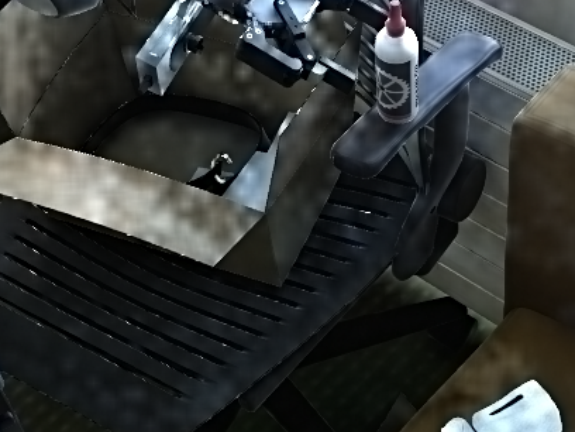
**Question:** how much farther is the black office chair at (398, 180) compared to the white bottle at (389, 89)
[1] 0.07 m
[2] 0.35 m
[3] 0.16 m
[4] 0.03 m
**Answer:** 2

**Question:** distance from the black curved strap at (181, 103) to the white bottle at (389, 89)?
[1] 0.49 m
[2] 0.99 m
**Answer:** 1

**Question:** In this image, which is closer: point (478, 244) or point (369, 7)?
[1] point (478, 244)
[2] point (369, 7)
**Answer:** 2

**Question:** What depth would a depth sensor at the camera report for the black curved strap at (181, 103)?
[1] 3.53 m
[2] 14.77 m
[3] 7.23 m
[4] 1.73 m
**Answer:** 4

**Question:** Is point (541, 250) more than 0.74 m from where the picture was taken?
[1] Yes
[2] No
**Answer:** 1

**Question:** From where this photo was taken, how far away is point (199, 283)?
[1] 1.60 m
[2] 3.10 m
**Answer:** 1

